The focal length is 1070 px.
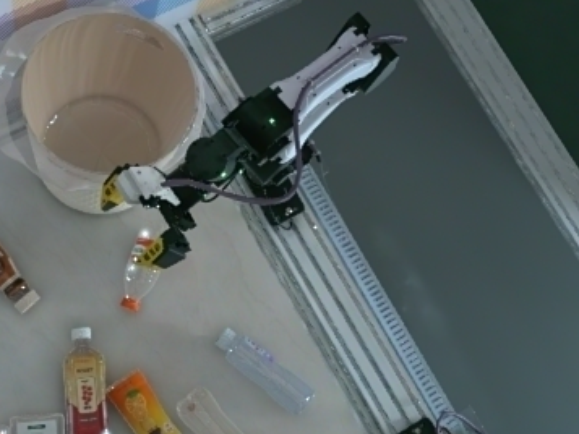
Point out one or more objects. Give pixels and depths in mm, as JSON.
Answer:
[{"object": "container", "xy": [68, 75], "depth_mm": 1755}, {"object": "clear plastic bottle", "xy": [270, 378], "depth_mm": 1774}]

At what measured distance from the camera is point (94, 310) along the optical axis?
5.872 ft

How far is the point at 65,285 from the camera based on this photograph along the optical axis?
5.871ft

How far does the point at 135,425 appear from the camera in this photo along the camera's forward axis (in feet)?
5.61

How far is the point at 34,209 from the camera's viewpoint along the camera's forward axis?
5.938 feet

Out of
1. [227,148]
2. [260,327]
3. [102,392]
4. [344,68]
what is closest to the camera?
[227,148]

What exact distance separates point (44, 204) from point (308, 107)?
574 millimetres

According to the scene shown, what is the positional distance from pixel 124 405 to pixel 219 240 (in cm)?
33.1

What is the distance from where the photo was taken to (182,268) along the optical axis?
1.84 meters

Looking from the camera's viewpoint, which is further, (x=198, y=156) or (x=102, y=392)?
(x=102, y=392)

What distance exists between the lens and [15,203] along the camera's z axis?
1.81 metres

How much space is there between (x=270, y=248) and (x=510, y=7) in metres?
1.43

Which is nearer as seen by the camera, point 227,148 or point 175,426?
point 227,148

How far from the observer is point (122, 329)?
1792 mm

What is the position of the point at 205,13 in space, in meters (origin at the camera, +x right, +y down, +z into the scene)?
(-0.157, -0.377, 1.967)

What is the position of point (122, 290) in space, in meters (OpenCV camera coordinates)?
(-0.281, 0.124, 1.807)

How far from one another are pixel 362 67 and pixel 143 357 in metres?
0.62

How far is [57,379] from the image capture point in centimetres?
175.0
